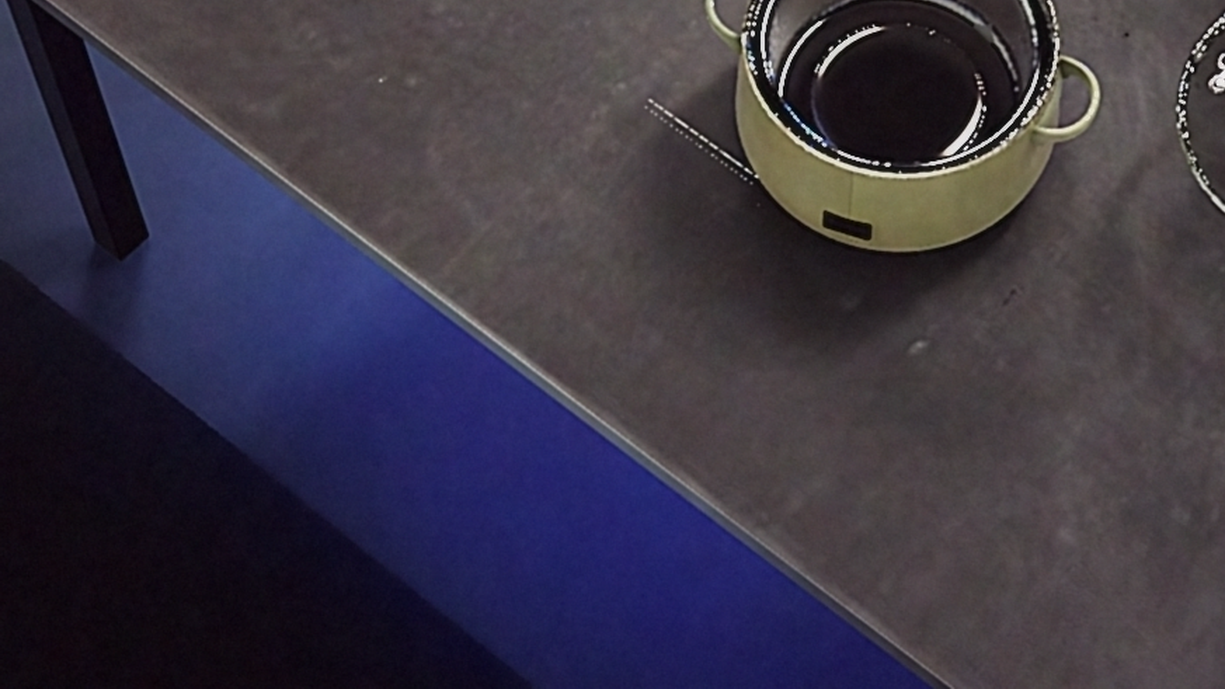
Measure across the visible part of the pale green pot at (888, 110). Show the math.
True size ≈ 25.7 cm
Edge pixels: (745, 151), (1052, 7)
Size in the image = √((1052 - 745)² + (151 - 7)²) = 339 px
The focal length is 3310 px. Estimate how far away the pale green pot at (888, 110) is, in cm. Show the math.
Depth = focal length · true size / size in the image = 3310 · 25.7 / 339 = 250.9 cm
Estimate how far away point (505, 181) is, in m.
2.557
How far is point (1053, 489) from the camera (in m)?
2.435
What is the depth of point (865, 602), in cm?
238.3
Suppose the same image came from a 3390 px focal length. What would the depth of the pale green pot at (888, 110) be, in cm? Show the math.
Depth = focal length · true size / size in the image = 3390 · 25.7 / 339 = 257.0 cm
